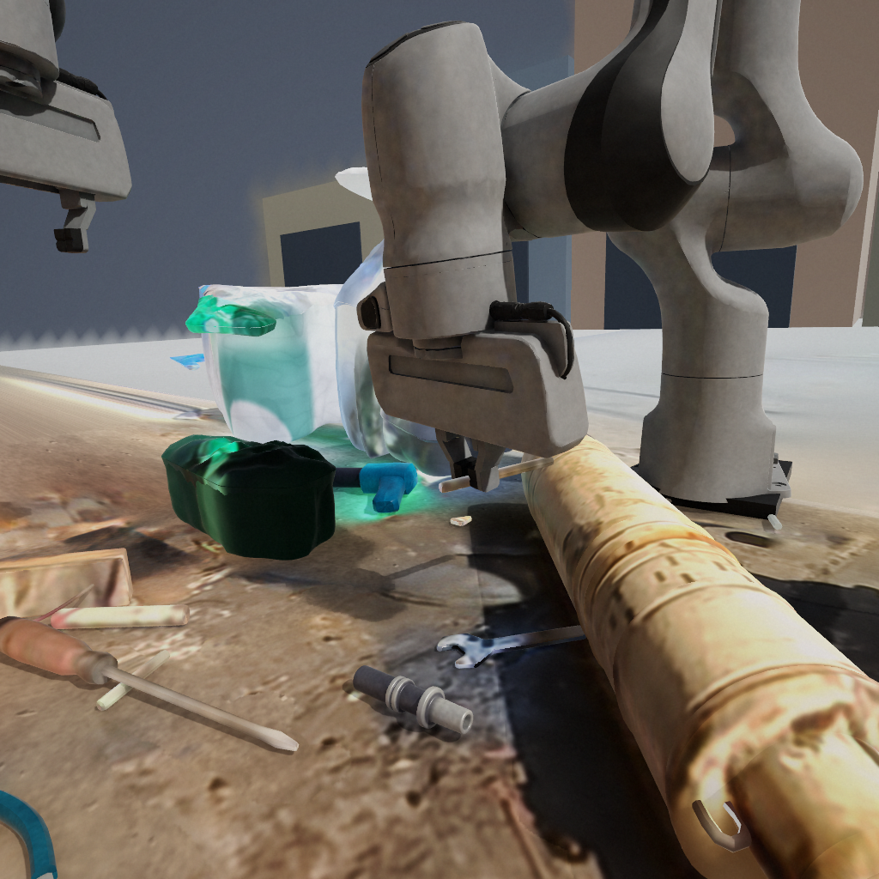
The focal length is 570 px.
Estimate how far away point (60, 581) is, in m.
0.48
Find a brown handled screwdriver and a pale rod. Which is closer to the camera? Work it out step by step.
Brown handled screwdriver: pixel (27, 637), depth ≈ 40.2 cm
Pale rod: pixel (166, 617), depth ≈ 45.1 cm
Depths: 40.2 < 45.1
Closer: brown handled screwdriver
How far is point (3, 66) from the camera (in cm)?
37.7
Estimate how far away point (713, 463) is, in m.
0.64
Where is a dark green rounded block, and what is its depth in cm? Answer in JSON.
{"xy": [256, 513], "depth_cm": 55.7}
